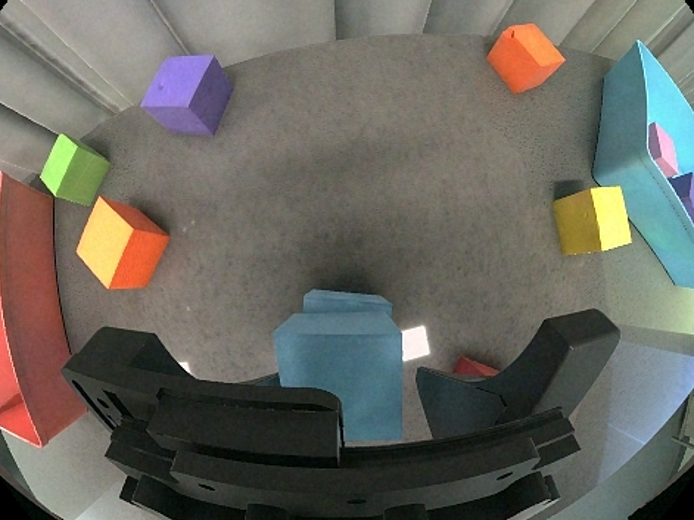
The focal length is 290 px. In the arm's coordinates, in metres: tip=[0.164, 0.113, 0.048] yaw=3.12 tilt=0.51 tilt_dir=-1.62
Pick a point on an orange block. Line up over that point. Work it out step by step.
Orange block: at (514, 62)
Spot straight below the gripper: (349, 359)
Offset right in the image: about 0.194 m
Offset up in the image: about 0.276 m
Image right, in the arm's axes = (cos(yaw), sin(yaw)) = (cos(3.12), sin(3.12)) = (-1.000, 0.022)
Image up, in the arm's axes = (-sin(yaw), cos(yaw)) = (-0.022, -1.000)
Move = offset right * image right + offset up * image up = 0.194 * (-1.000, 0.022) + 0.276 * (-0.022, -1.000) = (-0.200, -0.272) m
New position = tip + move = (0.164, 0.113) + (-0.200, -0.272) = (-0.036, -0.159) m
Length of the move = sqrt((-0.200)^2 + (-0.272)^2) = 0.338 m
Already lined up (within 0.02 m)? 0.338 >= 0.02, so no
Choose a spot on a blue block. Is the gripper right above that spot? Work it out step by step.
Blue block: at (317, 298)
Spot straight below the gripper: (349, 359)
Offset right in the image: about -0.020 m
Offset up in the image: about 0.043 m
Image right, in the arm's axes = (cos(yaw), sin(yaw)) = (cos(3.12), sin(3.12)) = (-1.000, 0.022)
Image up, in the arm's axes = (-sin(yaw), cos(yaw)) = (-0.022, -1.000)
Move = offset right * image right + offset up * image up = -0.020 * (-1.000, 0.022) + 0.043 * (-0.022, -1.000) = (0.019, -0.043) m
New position = tip + move = (0.164, 0.113) + (0.019, -0.043) = (0.183, 0.070) m
Length of the move = sqrt(0.019^2 + (-0.043)^2) = 0.047 m
Lined up (within 0.02 m)? 0.047 >= 0.02, so no
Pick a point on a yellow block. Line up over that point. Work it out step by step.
Yellow block: at (601, 224)
Spot straight below the gripper: (349, 359)
Offset right in the image: about 0.236 m
Offset up in the image: about 0.088 m
Image right, in the arm's axes = (cos(yaw), sin(yaw)) = (cos(3.12), sin(3.12)) = (-1.000, 0.022)
Image up, in the arm's axes = (-sin(yaw), cos(yaw)) = (-0.022, -1.000)
Move = offset right * image right + offset up * image up = 0.236 * (-1.000, 0.022) + 0.088 * (-0.022, -1.000) = (-0.238, -0.083) m
New position = tip + move = (0.164, 0.113) + (-0.238, -0.083) = (-0.074, 0.030) m
Length of the move = sqrt((-0.238)^2 + (-0.083)^2) = 0.252 m
Already lined up (within 0.02 m)? 0.252 >= 0.02, so no
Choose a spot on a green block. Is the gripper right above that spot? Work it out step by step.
Green block: at (71, 159)
Spot straight below the gripper: (349, 359)
Offset right in the image: about -0.288 m
Offset up in the image: about 0.177 m
Image right, in the arm's axes = (cos(yaw), sin(yaw)) = (cos(3.12), sin(3.12)) = (-1.000, 0.022)
Image up, in the arm's axes = (-sin(yaw), cos(yaw)) = (-0.022, -1.000)
Move = offset right * image right + offset up * image up = -0.288 * (-1.000, 0.022) + 0.177 * (-0.022, -1.000) = (0.284, -0.183) m
New position = tip + move = (0.164, 0.113) + (0.284, -0.183) = (0.448, -0.070) m
Length of the move = sqrt(0.284^2 + (-0.183)^2) = 0.338 m
Lined up (within 0.02 m)? 0.338 >= 0.02, so no
